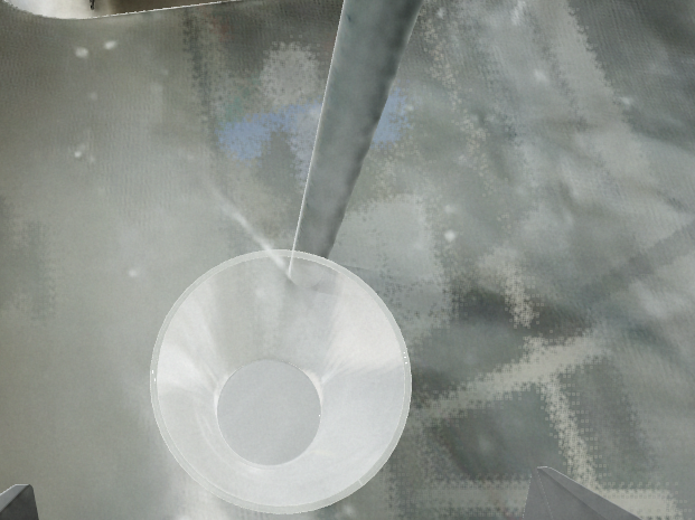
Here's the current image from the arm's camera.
**Question:** so is pixel (312, 177) left of the tool tip or what
(Y/N)
**Answer:** N

**Question:** The gripper tips — how far from the translucent plastic cup (cm)?
**Answer:** 14.2 cm

**Question:** Are my finger tips less than 5.7 cm off from pixel (306, 221)? (Y/N)
**Answer:** N

**Question:** Relative to the TCP, is pixel (378, 84) off to the right? (Y/N)
**Answer:** Y

**Question:** quick one: wrist camera frame, up or down for the fingers to point at pixel (378, 84)
**Answer:** Up

